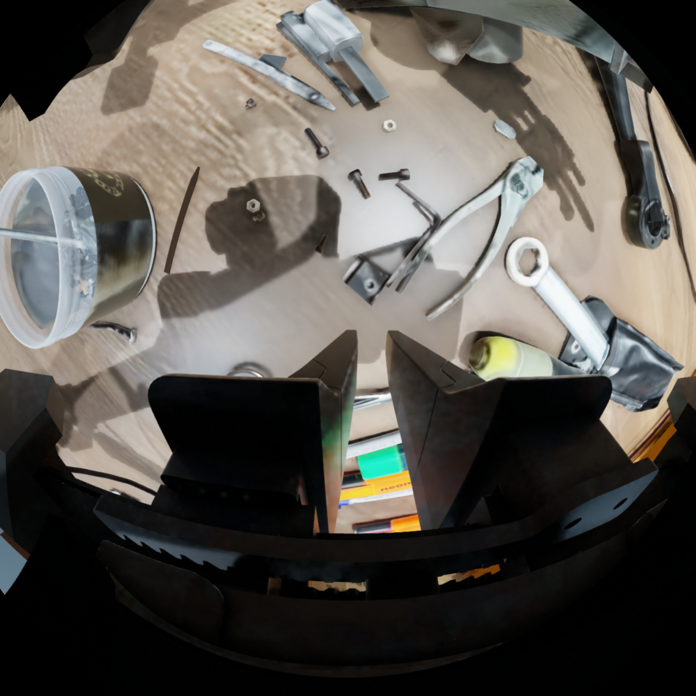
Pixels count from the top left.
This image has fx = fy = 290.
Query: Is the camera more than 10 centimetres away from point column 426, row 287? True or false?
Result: True.
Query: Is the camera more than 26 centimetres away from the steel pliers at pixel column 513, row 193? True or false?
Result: False.
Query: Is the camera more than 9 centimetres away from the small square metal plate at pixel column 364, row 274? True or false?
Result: True.
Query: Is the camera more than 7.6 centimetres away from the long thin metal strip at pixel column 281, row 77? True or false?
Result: True.
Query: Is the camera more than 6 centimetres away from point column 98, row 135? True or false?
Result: True.
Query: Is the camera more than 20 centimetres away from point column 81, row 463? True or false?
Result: True.
